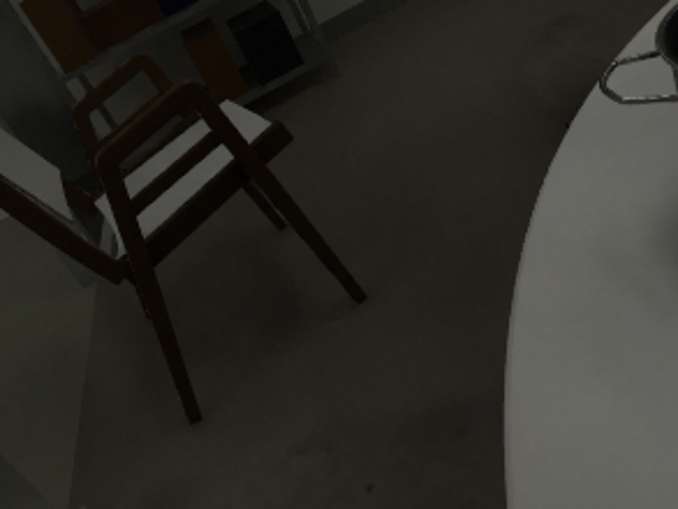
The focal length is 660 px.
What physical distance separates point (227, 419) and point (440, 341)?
0.473 meters

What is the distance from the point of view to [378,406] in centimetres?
128.3

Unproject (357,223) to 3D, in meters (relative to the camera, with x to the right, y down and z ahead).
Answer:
(0.047, -0.089, 1.798)

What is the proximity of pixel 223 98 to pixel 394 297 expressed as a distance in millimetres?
675

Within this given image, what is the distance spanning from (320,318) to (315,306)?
0.158 feet

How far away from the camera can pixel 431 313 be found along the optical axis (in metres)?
1.413

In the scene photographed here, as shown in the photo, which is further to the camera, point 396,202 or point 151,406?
point 396,202

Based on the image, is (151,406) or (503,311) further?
(151,406)

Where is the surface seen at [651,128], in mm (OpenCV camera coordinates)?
(139, -57, 299)

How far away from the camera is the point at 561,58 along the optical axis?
2.037 m

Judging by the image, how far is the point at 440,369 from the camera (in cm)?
128.9

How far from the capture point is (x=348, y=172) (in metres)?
2.044

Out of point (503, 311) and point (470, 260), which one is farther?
point (470, 260)

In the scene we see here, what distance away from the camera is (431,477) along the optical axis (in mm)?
1125

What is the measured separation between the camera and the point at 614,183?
281 mm

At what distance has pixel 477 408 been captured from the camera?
3.900 ft

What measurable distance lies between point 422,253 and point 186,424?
0.653 m
